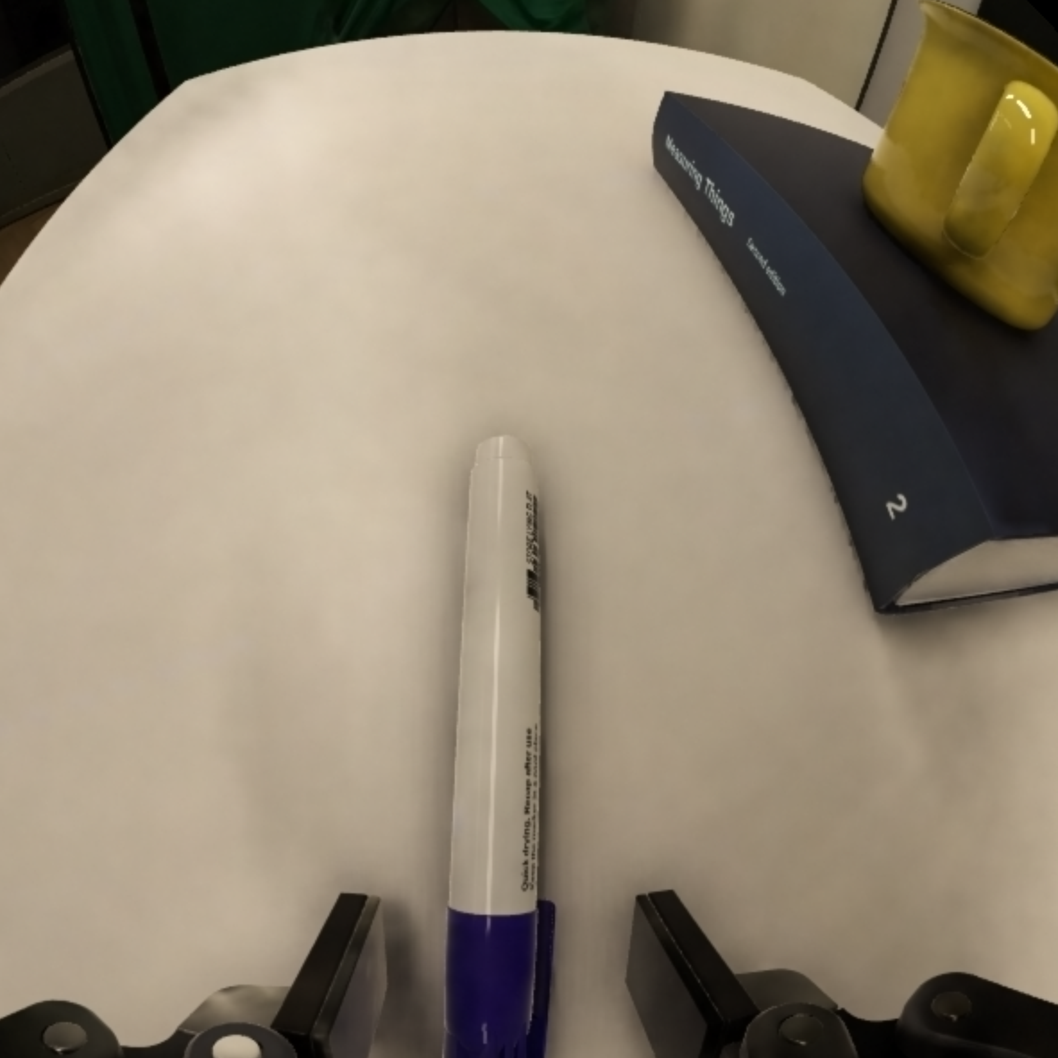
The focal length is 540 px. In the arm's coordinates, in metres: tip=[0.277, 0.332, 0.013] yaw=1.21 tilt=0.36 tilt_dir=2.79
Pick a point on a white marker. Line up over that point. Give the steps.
White marker: at (493, 711)
Going straight down, the gripper lands at: (506, 933)
Error right in the image: about -0.003 m
Error up in the image: about 0.041 m
Image right, in the arm's axes = (cos(yaw), sin(yaw)) = (cos(1.21), sin(1.21)) = (0.353, 0.936)
Image up, in the arm's axes = (-sin(yaw), cos(yaw)) = (-0.936, 0.353)
Move = error right * image right + error up * image up = -0.003 * (0.353, 0.936) + 0.041 * (-0.936, 0.353) = (-0.039, 0.012) m
Goal = tip + move = (0.277, 0.332) + (-0.039, 0.012) = (0.238, 0.344) m
Distance to move = sqrt((-0.039)^2 + 0.012^2) = 0.041 m
Lined up already (within 0.02 m)? 0.041 >= 0.02, so no
